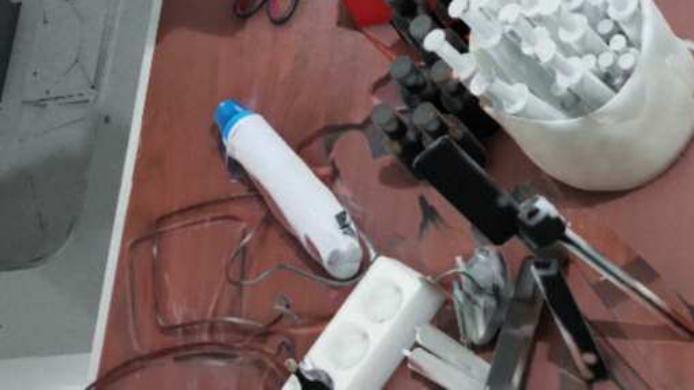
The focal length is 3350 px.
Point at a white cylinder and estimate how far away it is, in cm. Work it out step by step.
Position in the image: (306, 221)
Edge pixels: (268, 206), (309, 169)
Apparent span = √((309 − 268)² + (206 − 169)²) = 55 px
Real span ≈ 4.6 cm
Depth = focal length × real span ÷ apparent span = 3350 × 4.6 ÷ 55 = 280.2 cm
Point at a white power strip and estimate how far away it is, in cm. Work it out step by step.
Position in the image: (375, 312)
Edge pixels: (334, 385), (417, 271)
Apparent span = √((417 − 334)² + (385 − 271)²) = 141 px
Real span ≈ 11.2 cm
Depth = focal length × real span ÷ apparent span = 3350 × 11.2 ÷ 141 = 266.1 cm
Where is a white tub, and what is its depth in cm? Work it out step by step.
Position in the image: (641, 132)
Edge pixels: (540, 166), (676, 36)
Apparent span = √((676 − 540)² + (166 − 36)²) = 188 px
Real span ≈ 15.3 cm
Depth = focal length × real span ÷ apparent span = 3350 × 15.3 ÷ 188 = 272.6 cm
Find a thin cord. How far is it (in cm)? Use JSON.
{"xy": [282, 314], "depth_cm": 270.1}
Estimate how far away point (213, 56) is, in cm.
291.0
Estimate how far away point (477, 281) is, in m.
2.624
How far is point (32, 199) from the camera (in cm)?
326.5
